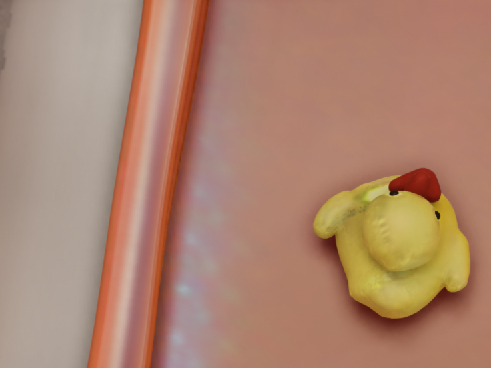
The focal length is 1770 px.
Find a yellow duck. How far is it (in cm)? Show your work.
Position in the image: (415, 235)
Endpoints: (365, 183), (426, 304)
Span in pixels = sqrt((426 - 365)**2 + (304 - 183)**2) = 136 px
True span ~ 3.0 cm
Distance from the camera = focal length * true span / span in pixels = 1770 * 3.0 / 136 = 39.0 cm
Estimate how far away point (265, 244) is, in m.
0.405
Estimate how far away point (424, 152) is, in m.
0.406
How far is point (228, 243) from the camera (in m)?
0.406
